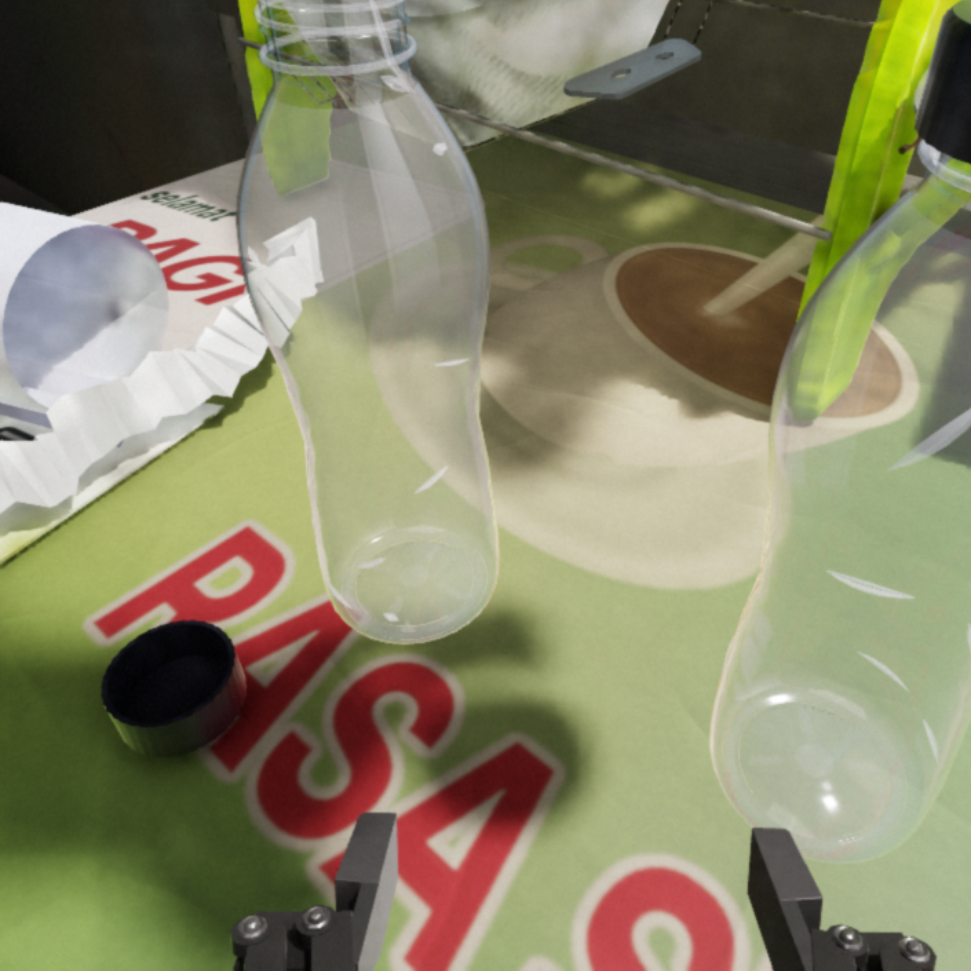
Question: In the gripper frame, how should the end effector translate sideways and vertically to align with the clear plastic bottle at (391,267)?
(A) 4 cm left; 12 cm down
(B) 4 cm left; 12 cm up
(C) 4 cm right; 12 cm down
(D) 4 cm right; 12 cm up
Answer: B

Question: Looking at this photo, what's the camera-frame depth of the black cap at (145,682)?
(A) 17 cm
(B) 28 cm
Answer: B

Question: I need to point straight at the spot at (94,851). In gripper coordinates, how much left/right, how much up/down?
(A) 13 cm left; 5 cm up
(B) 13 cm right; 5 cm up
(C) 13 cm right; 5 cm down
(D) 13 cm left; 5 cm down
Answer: D

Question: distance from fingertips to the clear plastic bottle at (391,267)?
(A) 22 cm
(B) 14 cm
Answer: B

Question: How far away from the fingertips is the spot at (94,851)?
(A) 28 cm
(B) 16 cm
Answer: B

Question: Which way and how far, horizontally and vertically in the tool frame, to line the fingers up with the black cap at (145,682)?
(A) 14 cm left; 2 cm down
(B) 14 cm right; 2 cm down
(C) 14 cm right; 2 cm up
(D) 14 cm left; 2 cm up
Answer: A

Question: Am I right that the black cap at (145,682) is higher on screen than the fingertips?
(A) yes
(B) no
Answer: A

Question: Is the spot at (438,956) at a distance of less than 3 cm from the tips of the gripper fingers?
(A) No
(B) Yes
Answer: A

